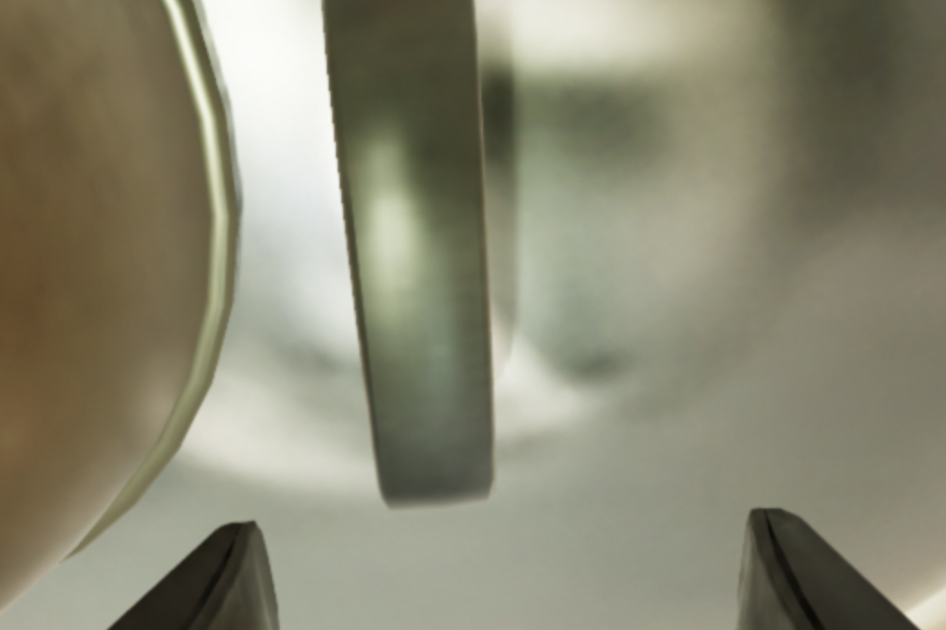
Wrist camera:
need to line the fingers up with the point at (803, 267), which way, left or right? right
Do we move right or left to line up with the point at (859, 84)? right
